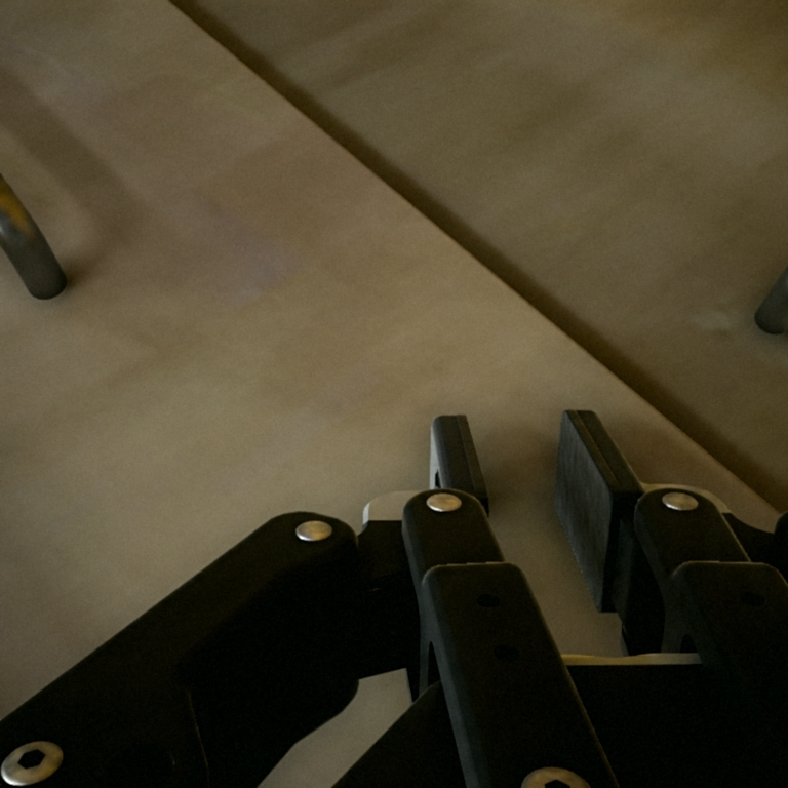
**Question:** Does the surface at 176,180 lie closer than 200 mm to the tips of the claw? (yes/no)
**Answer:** yes

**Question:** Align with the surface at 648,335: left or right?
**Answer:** right

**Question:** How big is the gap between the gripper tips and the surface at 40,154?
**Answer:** approx. 141 mm

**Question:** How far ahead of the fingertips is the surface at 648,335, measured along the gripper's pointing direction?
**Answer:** approx. 52 mm

